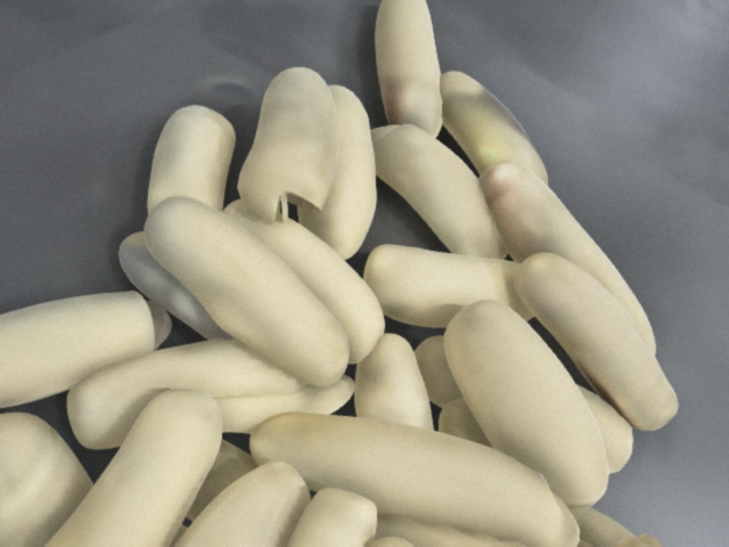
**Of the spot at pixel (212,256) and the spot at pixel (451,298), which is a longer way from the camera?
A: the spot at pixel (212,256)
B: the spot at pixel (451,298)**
B

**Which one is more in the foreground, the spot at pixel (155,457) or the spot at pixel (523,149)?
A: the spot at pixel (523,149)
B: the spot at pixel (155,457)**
B

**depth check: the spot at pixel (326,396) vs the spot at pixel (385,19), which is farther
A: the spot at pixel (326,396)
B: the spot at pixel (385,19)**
B

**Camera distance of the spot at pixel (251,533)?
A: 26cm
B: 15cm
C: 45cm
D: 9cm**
B

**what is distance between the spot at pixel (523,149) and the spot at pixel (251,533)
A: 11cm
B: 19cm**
B

